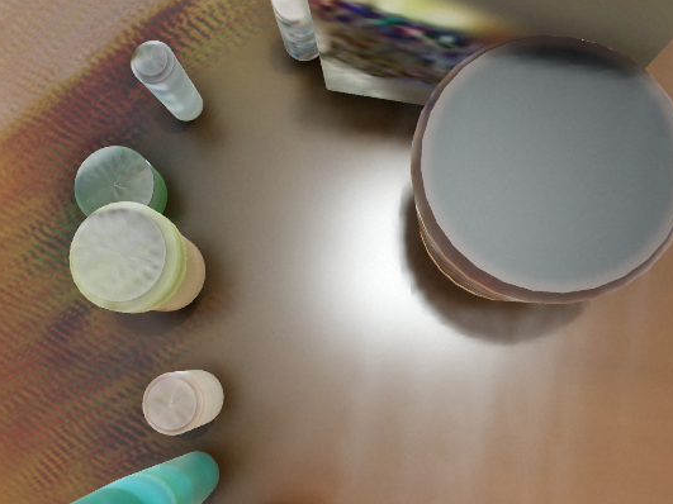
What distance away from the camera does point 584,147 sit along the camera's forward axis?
0.26 metres

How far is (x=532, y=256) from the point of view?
26.0 cm

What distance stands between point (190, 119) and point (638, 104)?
187 millimetres

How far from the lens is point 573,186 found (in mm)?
262

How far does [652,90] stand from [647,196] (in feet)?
0.11

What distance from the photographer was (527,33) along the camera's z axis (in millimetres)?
270

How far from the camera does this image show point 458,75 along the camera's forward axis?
267mm

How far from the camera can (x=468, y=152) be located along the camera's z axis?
0.26 m

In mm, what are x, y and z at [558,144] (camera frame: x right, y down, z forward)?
(66, -32, 263)

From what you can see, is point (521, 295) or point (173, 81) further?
point (173, 81)

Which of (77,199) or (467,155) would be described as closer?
(467,155)

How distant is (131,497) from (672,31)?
198 mm

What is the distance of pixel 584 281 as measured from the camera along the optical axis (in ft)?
0.85

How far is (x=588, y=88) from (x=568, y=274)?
0.185ft

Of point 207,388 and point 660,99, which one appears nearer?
point 660,99

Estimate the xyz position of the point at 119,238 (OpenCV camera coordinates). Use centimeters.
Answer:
(-7.4, -0.5, 30.0)

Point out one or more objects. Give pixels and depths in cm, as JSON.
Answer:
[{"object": "beige jar", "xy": [176, 409], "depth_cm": 31.6}, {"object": "pale green jar", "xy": [137, 266], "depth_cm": 29.9}, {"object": "white tube", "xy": [178, 88], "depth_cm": 33.2}, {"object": "grey-topped round container", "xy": [598, 182], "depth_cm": 26.1}]

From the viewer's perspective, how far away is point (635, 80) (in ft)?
0.87
